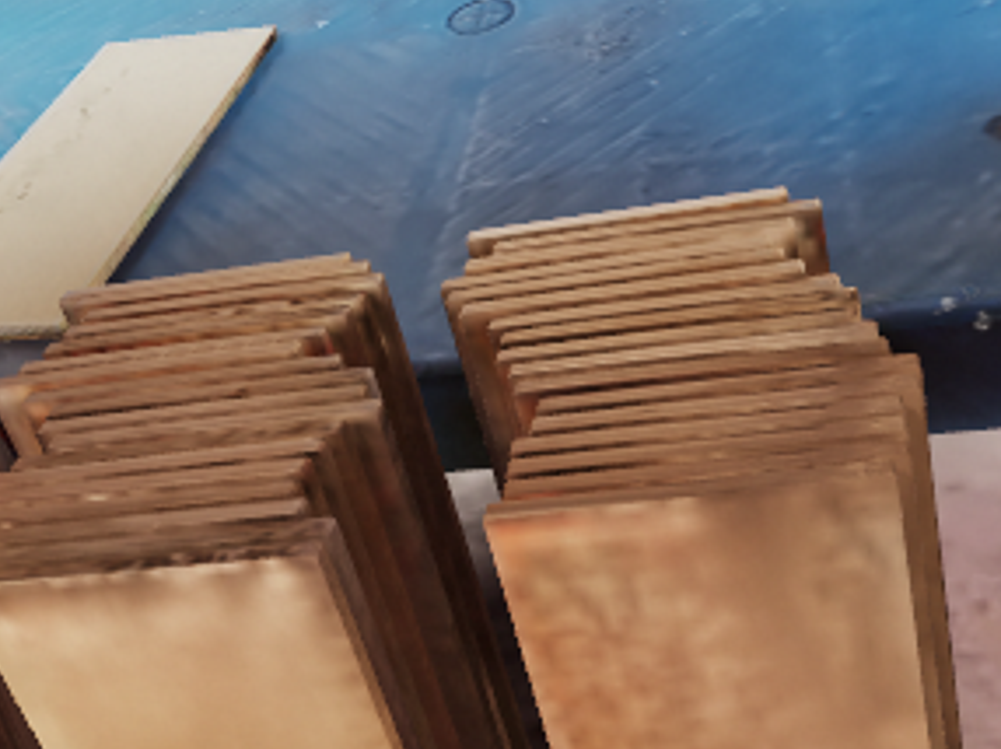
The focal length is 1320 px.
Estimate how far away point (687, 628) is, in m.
0.365
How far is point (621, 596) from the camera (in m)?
0.362
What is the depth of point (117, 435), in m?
0.411
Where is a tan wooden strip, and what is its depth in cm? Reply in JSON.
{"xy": [610, 218], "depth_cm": 44.2}
